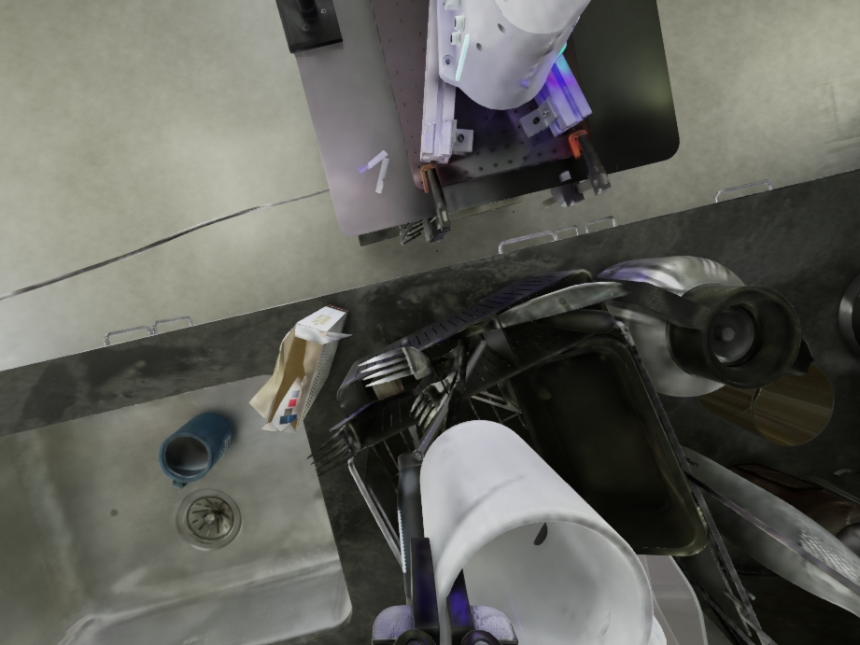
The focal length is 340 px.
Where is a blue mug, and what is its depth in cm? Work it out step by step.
Location: (209, 428)
Endpoints: (180, 427), (211, 467)
Apparent size = √((211 - 180)² + (467 - 427)²) = 51 px
Real size ≈ 8.1 cm
Depth = focal length · real size / apparent size = 340 · 8.1 / 51 = 54.0 cm
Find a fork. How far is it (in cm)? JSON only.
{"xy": [356, 434], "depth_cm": 31.6}
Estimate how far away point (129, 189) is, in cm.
127.0
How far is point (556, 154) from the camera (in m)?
0.57
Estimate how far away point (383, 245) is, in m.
1.32
